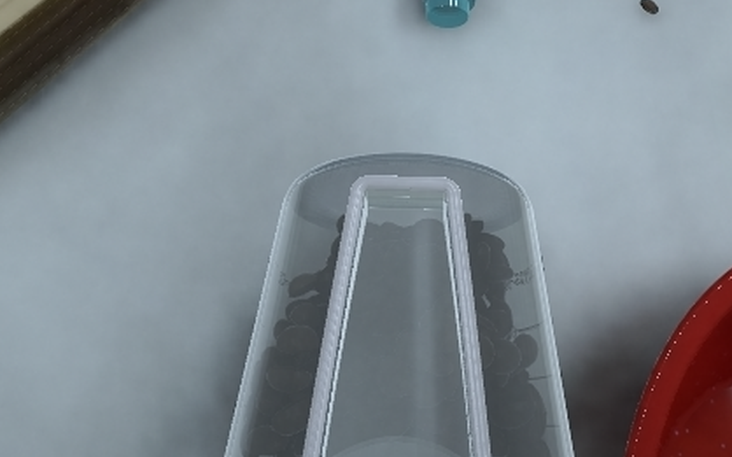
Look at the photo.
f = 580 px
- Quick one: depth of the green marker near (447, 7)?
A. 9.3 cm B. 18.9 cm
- B
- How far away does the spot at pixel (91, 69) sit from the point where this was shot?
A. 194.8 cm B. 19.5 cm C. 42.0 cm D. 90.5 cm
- B
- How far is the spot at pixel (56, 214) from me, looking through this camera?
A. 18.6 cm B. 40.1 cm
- A
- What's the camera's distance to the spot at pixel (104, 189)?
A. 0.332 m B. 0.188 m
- B
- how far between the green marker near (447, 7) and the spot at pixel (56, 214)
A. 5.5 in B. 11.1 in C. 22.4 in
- A
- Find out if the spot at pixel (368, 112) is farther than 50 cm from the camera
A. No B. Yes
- A
